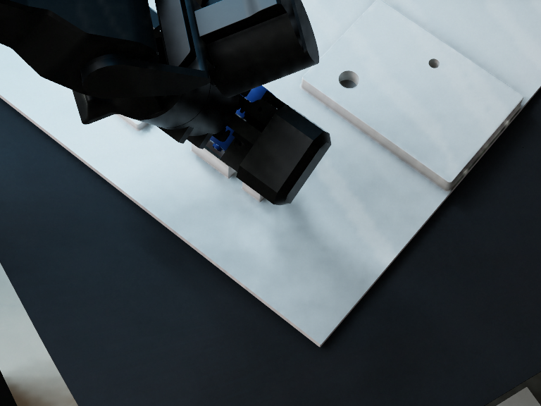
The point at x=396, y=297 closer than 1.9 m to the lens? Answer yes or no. yes
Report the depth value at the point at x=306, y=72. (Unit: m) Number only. 0.973
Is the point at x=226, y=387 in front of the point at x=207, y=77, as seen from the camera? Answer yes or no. no
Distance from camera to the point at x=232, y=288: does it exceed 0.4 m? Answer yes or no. yes
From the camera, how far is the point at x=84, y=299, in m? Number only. 0.897
